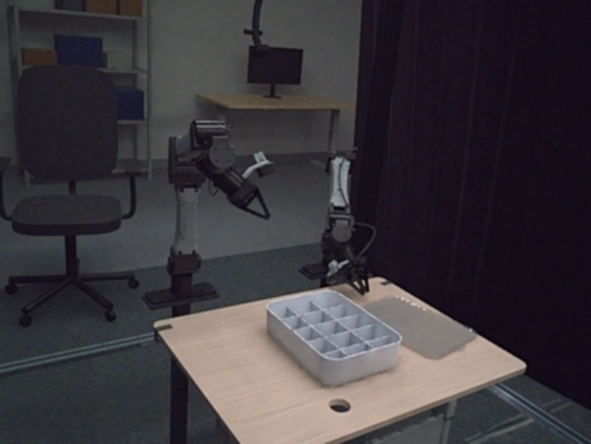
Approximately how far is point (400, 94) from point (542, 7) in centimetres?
90.9

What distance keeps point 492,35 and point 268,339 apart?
1.724m

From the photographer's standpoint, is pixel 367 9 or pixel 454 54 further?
pixel 367 9

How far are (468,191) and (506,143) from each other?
1.091 ft

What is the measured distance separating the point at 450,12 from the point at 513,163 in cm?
76.6

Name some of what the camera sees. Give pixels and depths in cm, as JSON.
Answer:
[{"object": "clear plastic lid", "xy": [440, 334], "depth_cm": 158.2}, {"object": "divided storage box", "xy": [369, 343], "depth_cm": 140.8}]

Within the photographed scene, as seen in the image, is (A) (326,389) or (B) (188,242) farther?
(B) (188,242)

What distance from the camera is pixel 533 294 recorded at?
244.6 cm

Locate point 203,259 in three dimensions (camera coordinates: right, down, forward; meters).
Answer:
(-0.563, 0.229, 3.489)

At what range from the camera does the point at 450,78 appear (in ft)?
8.850

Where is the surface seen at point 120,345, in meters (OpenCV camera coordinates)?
(-0.757, 0.533, 2.462)

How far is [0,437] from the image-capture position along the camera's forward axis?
1.906 meters

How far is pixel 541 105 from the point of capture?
2308 mm

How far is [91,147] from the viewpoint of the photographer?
2.865 meters

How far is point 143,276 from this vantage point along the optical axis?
3.191m

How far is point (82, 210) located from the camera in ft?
8.853

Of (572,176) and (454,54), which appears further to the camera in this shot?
(454,54)

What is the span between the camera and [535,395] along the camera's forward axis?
7.890 ft
